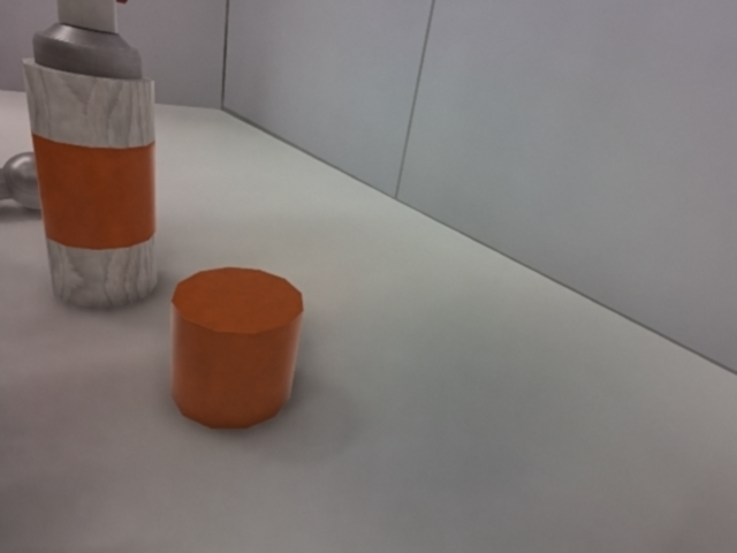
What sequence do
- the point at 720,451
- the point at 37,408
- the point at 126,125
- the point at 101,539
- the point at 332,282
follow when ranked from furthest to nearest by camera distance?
the point at 332,282
the point at 720,451
the point at 126,125
the point at 37,408
the point at 101,539

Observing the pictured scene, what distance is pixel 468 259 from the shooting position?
335mm

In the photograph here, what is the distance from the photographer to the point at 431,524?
13.5 centimetres

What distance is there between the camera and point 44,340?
0.172 m

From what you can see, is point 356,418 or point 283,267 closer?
point 356,418

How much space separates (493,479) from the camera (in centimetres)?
15.5

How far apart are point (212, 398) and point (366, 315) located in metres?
0.106

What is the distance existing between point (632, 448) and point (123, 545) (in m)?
0.185

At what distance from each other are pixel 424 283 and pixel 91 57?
200mm

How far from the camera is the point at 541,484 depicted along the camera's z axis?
15.8cm

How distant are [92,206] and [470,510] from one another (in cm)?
17.6

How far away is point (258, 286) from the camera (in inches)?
6.28

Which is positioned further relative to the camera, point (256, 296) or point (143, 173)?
point (143, 173)

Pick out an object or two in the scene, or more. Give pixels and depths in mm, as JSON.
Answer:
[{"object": "container", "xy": [70, 73], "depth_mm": 156}, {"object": "orange lid", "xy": [241, 334], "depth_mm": 134}]

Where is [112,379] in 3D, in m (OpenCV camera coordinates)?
(-0.092, 0.037, 0.161)

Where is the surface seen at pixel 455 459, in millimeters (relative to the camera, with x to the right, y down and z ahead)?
(31, 65, 160)

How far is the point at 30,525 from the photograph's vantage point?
11.3 cm

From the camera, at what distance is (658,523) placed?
0.153 meters
